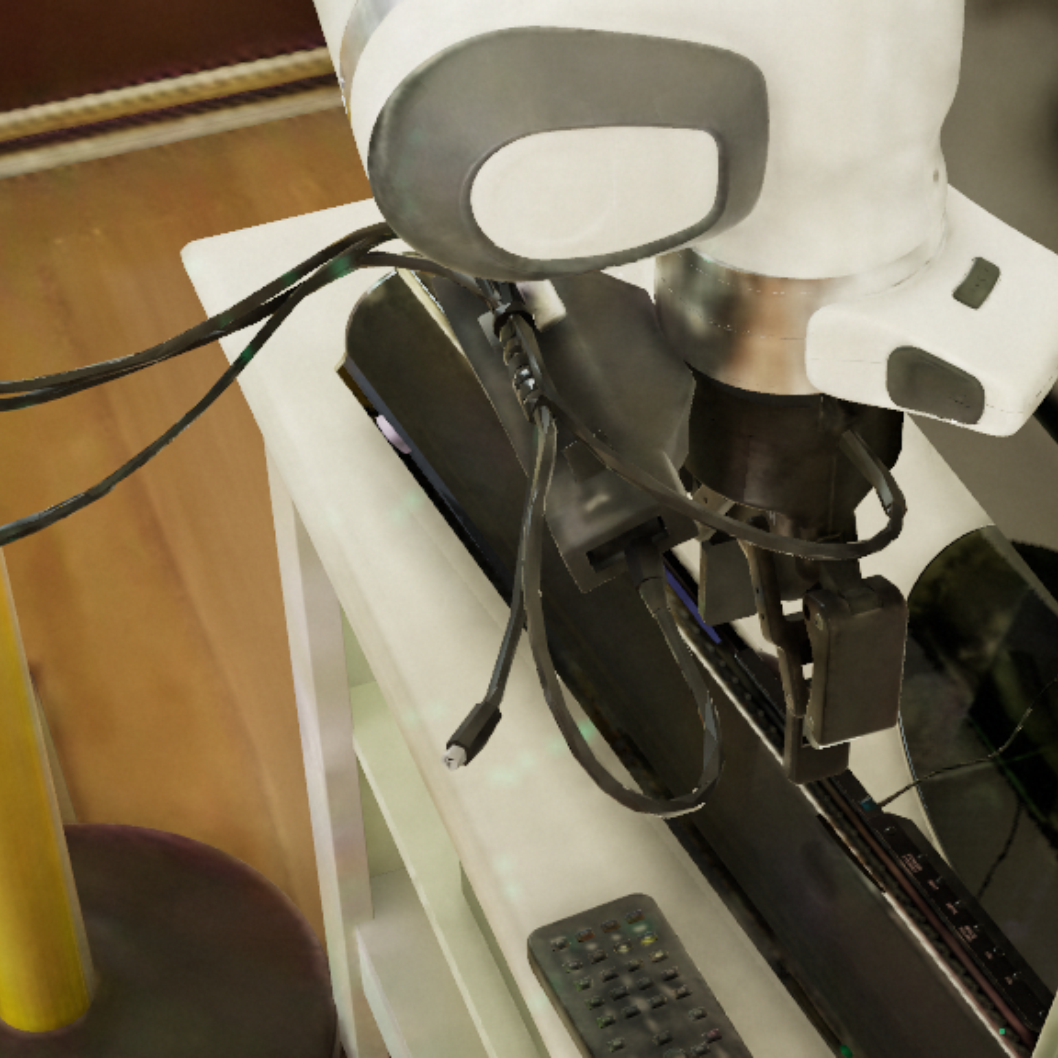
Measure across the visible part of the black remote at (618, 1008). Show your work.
Real span ~ 5.7 cm
Opposite edges: (571, 1038), (694, 961)
Span in pixels = sqrt((694 - 571)**2 + (1038 - 961)**2) = 145 px
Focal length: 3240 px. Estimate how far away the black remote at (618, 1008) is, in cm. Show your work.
Distance from the camera = focal length * real span / span in pixels = 3240 * 5.7 / 145 = 127.4 cm
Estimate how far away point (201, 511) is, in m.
2.406
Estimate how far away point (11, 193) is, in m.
2.702
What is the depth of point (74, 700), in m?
2.263
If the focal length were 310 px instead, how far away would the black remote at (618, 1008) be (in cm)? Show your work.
Distance from the camera = focal length * real span / span in pixels = 310 * 5.7 / 145 = 12.2 cm
